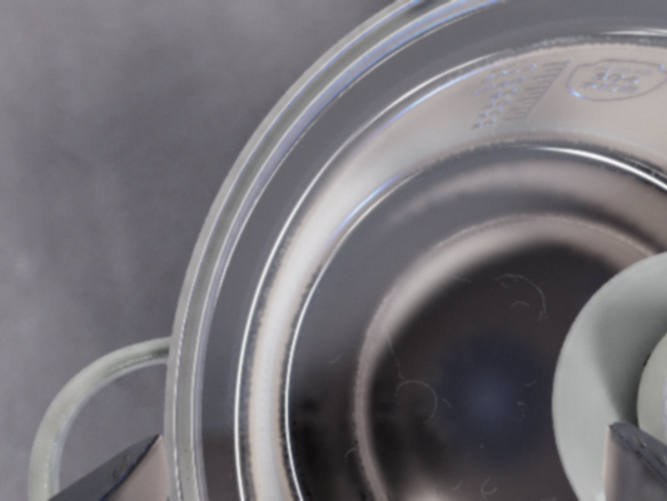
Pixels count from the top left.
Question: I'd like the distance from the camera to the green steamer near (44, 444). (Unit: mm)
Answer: Around 205 mm.

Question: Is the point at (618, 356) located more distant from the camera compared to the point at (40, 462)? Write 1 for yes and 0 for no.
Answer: 0

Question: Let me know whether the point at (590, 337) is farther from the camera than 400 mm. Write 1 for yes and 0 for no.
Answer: 0

